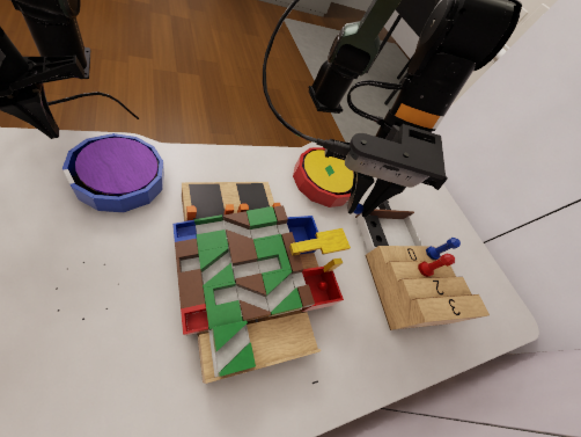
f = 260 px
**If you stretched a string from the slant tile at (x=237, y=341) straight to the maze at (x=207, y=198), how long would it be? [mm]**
About 243 millimetres.

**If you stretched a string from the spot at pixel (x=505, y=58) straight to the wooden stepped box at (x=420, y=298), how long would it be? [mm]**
About 638 millimetres.

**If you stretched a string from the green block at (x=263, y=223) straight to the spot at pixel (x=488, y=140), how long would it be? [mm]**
About 657 millimetres.

